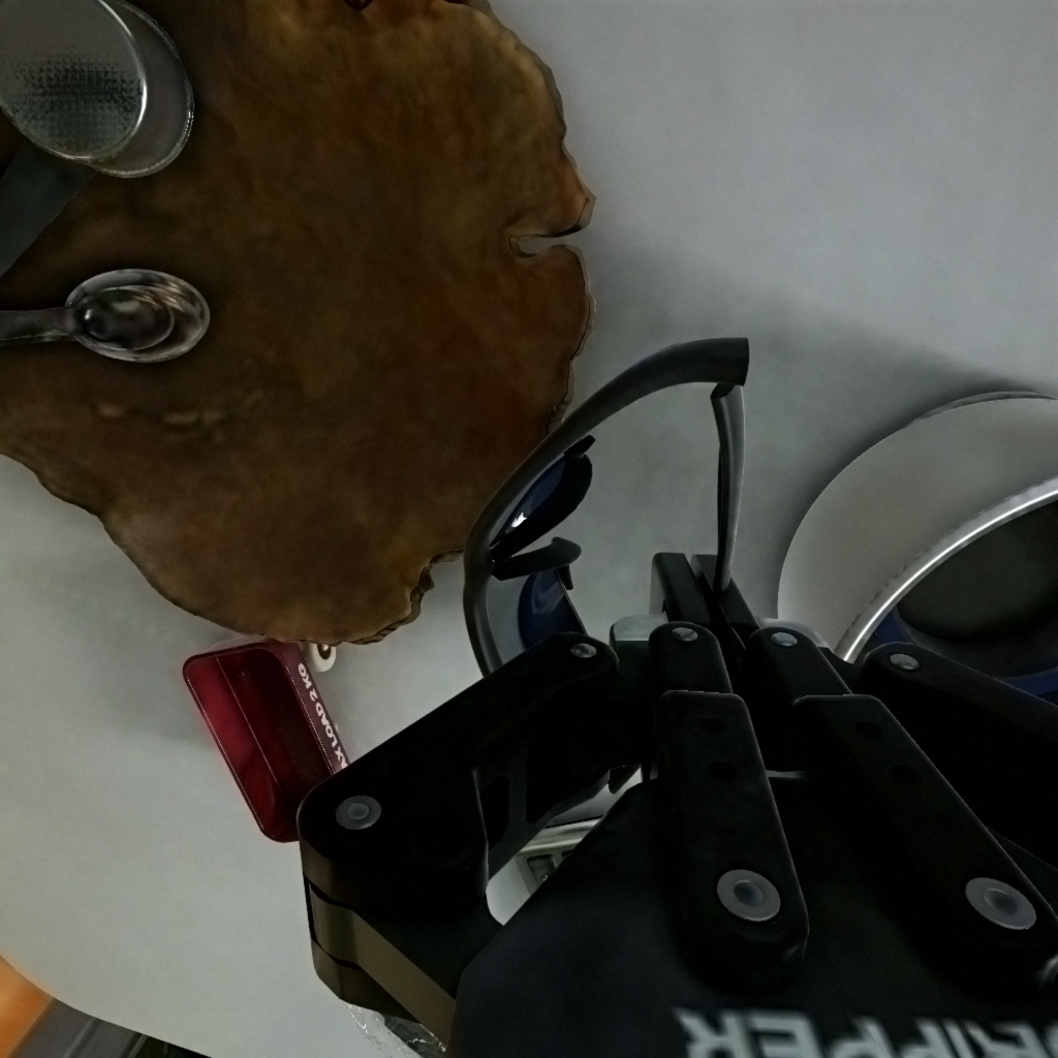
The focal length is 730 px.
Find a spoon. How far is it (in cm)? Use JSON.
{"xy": [127, 309], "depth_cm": 27.5}
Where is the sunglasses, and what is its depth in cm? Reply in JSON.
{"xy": [528, 615], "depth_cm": 19.9}
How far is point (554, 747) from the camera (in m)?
0.124
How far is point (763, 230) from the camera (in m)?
0.254
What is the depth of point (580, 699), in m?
0.115
